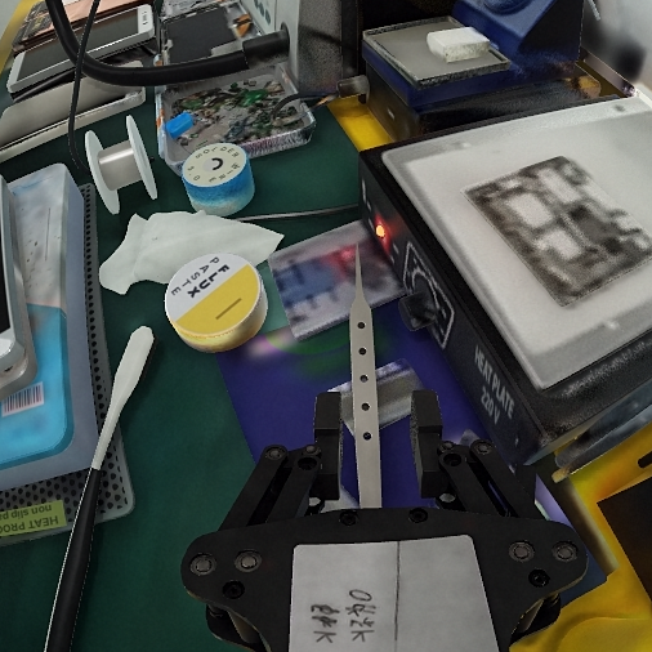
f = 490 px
Q: to reach the white framed phone at pixel x=125, y=34 the gripper should move how much each direction in its frame
[a] right by 22.2 cm, up by 15.8 cm, forward by 32.1 cm
[b] right by 22.2 cm, down by 15.8 cm, forward by 32.1 cm
[c] left by 22.2 cm, down by 15.8 cm, forward by 32.1 cm
[d] left by 22.2 cm, up by 15.8 cm, forward by 32.1 cm
A: d
Q: Aligning with the surface at x=639, y=275. Lateral correction? Vertical correction?
[a] left by 11.2 cm, up by 3.1 cm
[b] right by 11.2 cm, down by 3.1 cm
[c] left by 11.2 cm, down by 3.1 cm
[d] right by 11.2 cm, up by 3.1 cm
A: d
Q: The silver metal tweezers at pixel x=358, y=343 sideways from the fingers: how far (centimetres)?
A: Left by 0.6 cm
